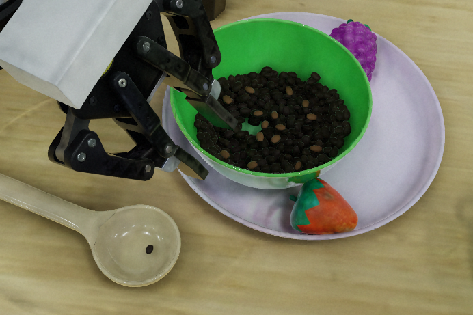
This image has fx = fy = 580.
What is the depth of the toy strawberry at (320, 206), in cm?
45.6
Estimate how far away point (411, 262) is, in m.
0.463
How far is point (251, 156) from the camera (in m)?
0.489
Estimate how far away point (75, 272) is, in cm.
44.3
